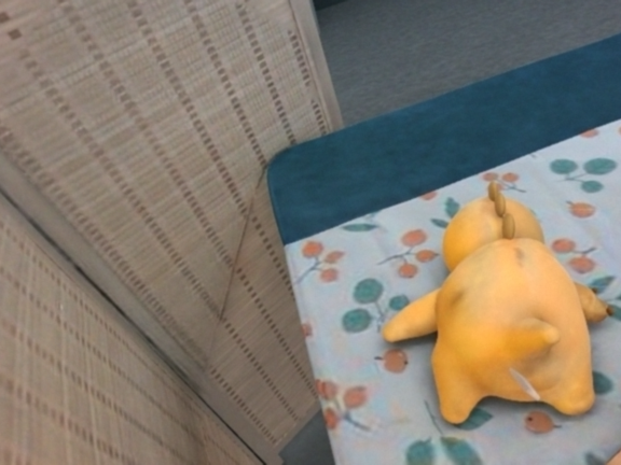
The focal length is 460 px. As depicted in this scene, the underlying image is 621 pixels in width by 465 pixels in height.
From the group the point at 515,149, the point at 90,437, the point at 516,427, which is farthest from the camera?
the point at 515,149

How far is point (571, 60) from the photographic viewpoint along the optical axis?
2.358 ft

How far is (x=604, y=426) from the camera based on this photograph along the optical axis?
33.9 cm

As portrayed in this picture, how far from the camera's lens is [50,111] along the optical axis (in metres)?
0.527

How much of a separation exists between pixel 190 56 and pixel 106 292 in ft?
1.112

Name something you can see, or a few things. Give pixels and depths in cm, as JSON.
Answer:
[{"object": "yellow plush toy", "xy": [532, 318], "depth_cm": 31.0}]

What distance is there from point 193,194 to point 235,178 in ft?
0.237

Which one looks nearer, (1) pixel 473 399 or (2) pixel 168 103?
(1) pixel 473 399

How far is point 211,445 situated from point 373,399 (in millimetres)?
470

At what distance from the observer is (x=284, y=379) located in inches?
39.13

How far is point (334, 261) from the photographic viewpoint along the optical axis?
0.542 meters

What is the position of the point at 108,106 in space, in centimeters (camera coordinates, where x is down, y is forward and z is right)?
(-15.2, 56.3, -24.2)

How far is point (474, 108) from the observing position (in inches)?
27.36

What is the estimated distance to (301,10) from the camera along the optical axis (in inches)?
26.66

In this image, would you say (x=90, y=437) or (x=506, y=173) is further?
(x=506, y=173)

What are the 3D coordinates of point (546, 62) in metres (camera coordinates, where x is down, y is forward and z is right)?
(-0.282, 0.734, 0.392)

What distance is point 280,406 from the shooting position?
3.357 feet

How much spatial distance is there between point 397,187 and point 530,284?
0.302 meters
